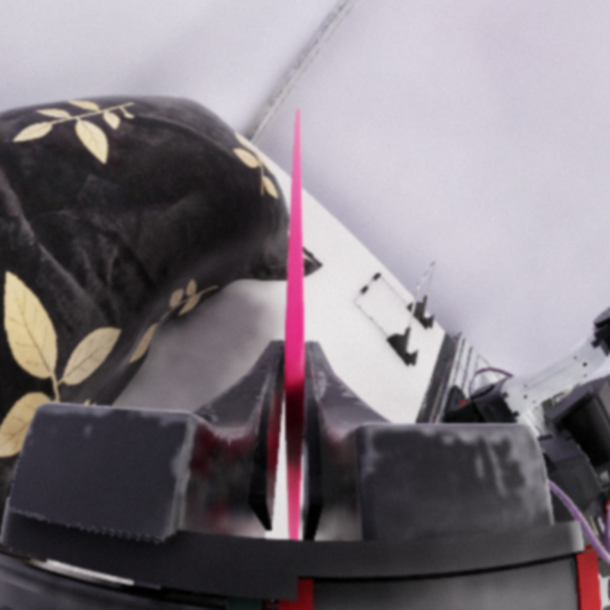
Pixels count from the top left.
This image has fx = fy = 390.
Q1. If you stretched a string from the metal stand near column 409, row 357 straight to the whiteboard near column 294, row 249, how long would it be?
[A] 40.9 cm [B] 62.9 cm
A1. [B]

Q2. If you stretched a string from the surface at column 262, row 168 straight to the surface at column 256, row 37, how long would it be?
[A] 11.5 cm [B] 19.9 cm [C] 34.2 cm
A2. [C]

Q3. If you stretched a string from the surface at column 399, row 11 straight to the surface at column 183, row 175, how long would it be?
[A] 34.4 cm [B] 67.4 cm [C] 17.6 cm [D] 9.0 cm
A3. [B]

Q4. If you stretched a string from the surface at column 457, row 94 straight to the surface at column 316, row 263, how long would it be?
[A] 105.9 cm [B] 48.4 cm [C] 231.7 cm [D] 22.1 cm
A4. [B]

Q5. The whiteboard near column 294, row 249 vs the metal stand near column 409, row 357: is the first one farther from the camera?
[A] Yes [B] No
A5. [B]

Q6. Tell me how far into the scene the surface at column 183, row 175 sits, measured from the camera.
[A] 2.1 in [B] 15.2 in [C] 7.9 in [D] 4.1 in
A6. [B]

